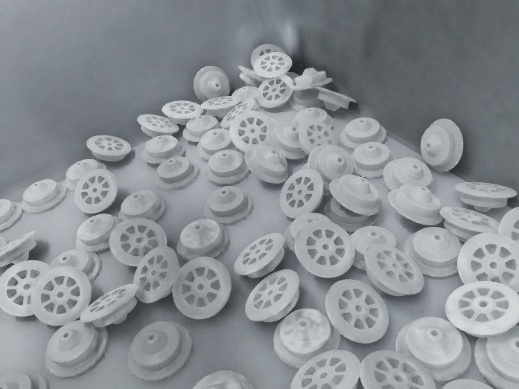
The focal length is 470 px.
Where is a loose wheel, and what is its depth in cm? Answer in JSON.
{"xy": [199, 287], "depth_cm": 21.4}
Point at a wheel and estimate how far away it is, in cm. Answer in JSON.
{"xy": [258, 263], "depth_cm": 21.3}
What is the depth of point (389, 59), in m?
0.27
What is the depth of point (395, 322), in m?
0.20
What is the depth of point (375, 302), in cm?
19.7
